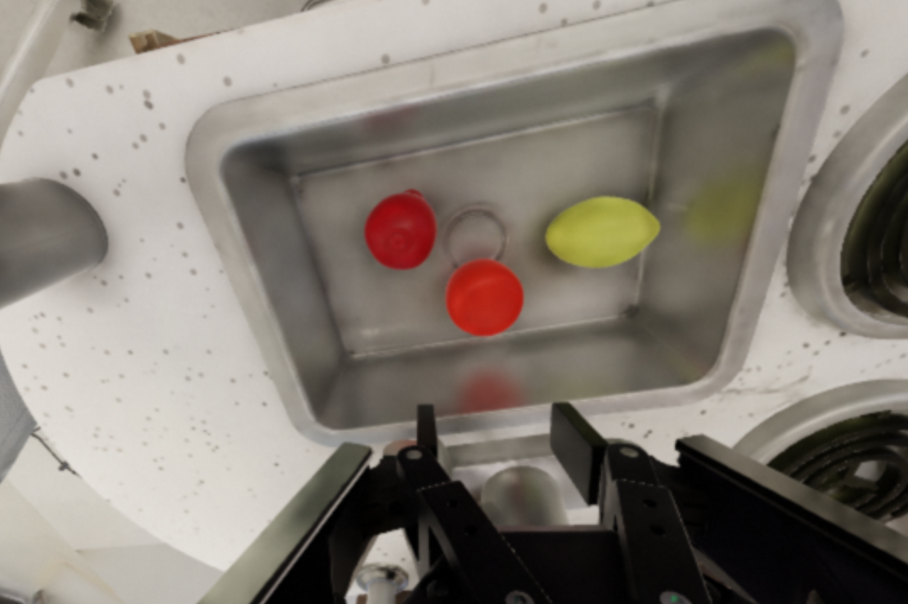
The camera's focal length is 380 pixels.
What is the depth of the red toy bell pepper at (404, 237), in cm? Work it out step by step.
Physical span ≈ 3.9 cm
Edge pixels: (384, 197), (418, 264)
Span in pixels = √((418 - 384)² + (264 - 197)²) = 75 px
Depth = focal length × physical span / span in pixels = 380 × 3.9 / 75 = 19.8 cm
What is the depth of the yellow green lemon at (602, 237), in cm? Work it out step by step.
Physical span ≈ 3.8 cm
Edge pixels: (602, 197), (602, 267)
Span in pixels = 267 - 197 = 70 px
Depth = focal length × physical span / span in pixels = 380 × 3.8 / 70 = 20.6 cm
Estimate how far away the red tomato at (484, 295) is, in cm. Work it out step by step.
Physical span ≈ 4.6 cm
Edge pixels: (484, 258), (484, 335)
Span in pixels = 335 - 258 = 77 px
Depth = focal length × physical span / span in pixels = 380 × 4.6 / 77 = 22.7 cm
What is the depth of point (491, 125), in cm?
19.4
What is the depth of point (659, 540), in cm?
7.5
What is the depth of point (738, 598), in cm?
7.0
